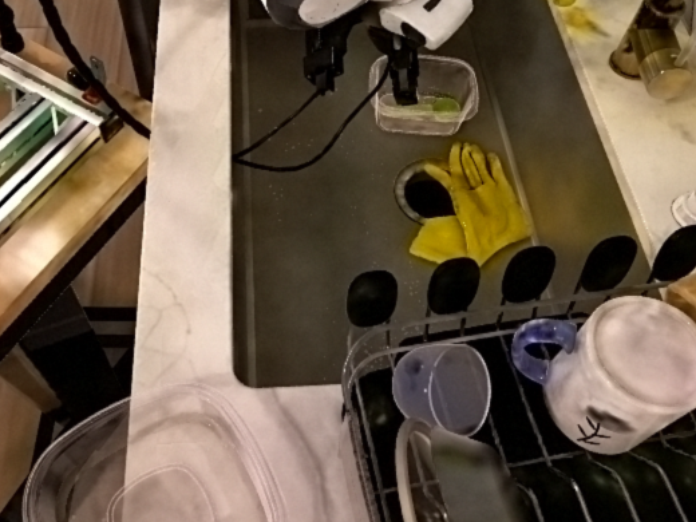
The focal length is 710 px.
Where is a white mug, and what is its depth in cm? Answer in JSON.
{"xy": [617, 384], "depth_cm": 43.9}
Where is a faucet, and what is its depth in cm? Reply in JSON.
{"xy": [645, 36], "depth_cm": 74.9}
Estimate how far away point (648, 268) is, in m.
0.693
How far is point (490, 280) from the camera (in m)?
0.925
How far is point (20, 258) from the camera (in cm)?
86.9
